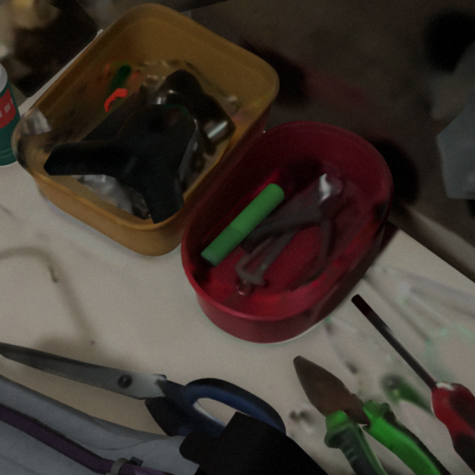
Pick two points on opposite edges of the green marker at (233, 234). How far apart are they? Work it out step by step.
True span ≈ 8.4 cm
Edge pixels: (206, 262), (280, 187)
Span in pixels = √((280 - 206)² + (262 - 187)²) = 105 px
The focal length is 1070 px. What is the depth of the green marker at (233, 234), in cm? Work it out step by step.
Depth = focal length · true span / span in pixels = 1070 · 8.4 / 105 = 85.6 cm
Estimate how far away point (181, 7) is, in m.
0.93
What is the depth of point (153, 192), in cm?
82.5
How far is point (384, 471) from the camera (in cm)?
73.8
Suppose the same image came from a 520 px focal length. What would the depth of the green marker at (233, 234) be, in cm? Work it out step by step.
Depth = focal length · true span / span in pixels = 520 · 8.4 / 105 = 41.6 cm
